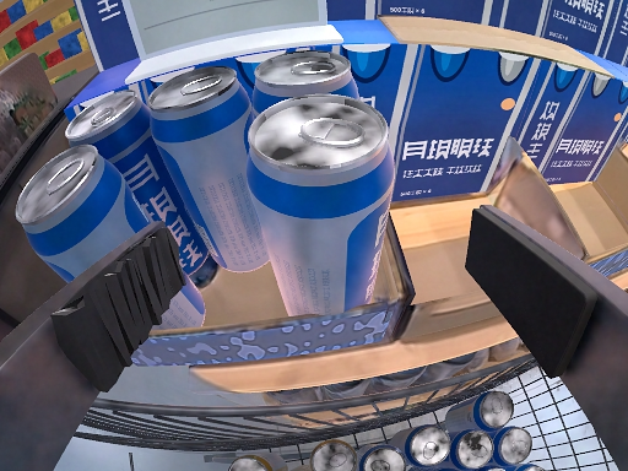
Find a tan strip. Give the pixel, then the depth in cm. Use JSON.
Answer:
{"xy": [482, 37], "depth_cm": 19.5}

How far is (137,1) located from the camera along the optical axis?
0.495ft

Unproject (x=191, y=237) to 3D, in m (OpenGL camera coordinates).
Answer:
(-0.099, -0.002, -0.240)

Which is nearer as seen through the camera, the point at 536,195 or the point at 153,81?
the point at 153,81

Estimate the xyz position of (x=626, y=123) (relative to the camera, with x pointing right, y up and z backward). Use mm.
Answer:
(403, 145, -236)

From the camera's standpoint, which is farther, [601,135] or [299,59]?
[601,135]

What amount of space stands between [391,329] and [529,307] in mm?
171

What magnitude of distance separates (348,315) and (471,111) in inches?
7.84

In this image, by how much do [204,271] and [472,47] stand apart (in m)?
0.29

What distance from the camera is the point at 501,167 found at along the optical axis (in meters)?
0.27

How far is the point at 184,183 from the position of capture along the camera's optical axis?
178 millimetres

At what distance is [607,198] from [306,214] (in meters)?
0.46

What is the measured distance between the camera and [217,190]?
183 mm

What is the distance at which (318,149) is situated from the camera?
111 millimetres

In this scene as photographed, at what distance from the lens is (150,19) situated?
164 millimetres

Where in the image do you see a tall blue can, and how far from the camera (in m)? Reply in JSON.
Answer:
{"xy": [328, 176], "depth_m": 0.102}

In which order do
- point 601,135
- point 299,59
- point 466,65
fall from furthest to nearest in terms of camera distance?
point 601,135, point 466,65, point 299,59

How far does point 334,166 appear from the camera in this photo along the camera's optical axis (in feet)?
0.33

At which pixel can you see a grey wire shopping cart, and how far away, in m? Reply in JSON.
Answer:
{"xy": [280, 409], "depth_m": 0.188}

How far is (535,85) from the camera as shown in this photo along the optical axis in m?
0.21
